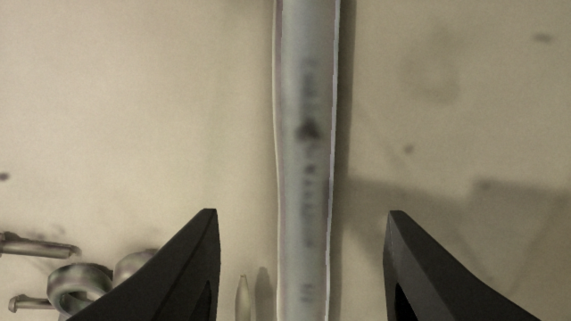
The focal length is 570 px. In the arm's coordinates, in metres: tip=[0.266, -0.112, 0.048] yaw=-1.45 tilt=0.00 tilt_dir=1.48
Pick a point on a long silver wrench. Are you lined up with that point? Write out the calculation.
Long silver wrench: pixel (304, 165)
Where the gripper would land: (301, 133)
Error right in the image: about 0.001 m
Error up in the image: about -0.010 m
Image right, in the arm's axes = (cos(yaw), sin(yaw)) = (cos(-1.45), sin(-1.45)) = (0.121, -0.993)
Image up, in the arm's axes = (-sin(yaw), cos(yaw)) = (0.993, 0.121)
Move = error right * image right + error up * image up = 0.001 * (0.121, -0.993) + (-0.010) * (0.993, 0.121) = (-0.010, -0.002) m
Goal = tip + move = (0.266, -0.112) + (-0.010, -0.002) = (0.256, -0.114) m
Length of the move = sqrt((-0.010)^2 + (-0.002)^2) = 0.010 m
Lined up (within 0.02 m)? 0.010 < 0.02, so yes
